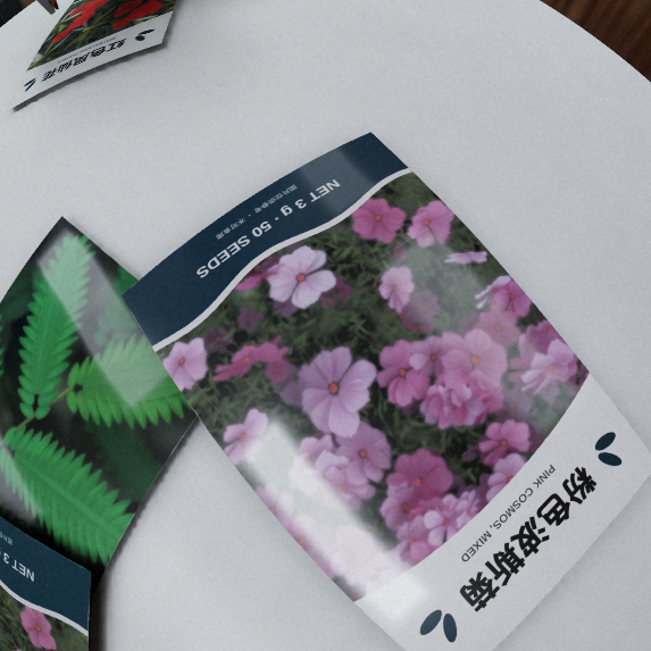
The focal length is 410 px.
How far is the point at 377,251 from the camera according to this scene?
0.137 m

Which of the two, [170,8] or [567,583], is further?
[170,8]

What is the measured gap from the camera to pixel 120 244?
0.154 meters

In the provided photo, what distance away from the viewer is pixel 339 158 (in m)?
0.151

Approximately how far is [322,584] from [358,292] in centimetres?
9.3

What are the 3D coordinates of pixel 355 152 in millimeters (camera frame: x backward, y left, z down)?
(-151, -9, -67)

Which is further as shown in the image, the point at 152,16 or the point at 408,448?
the point at 152,16

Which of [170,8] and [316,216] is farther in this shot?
[170,8]

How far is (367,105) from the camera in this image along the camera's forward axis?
0.550 ft

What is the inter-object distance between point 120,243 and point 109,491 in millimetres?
93

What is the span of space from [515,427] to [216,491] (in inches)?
3.85

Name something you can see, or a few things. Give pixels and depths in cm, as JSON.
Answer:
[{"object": "pink flower seed packet", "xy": [475, 399], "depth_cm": 12.0}, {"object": "red flower seed packet", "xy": [147, 24], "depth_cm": 20.5}]

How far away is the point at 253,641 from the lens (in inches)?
4.16

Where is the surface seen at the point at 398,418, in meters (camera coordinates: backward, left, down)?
(-0.119, -0.021, 0.028)

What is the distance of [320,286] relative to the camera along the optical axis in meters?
0.133

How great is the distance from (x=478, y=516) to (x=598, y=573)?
5.6 centimetres

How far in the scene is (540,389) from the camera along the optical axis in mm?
120

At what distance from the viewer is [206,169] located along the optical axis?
6.34 inches
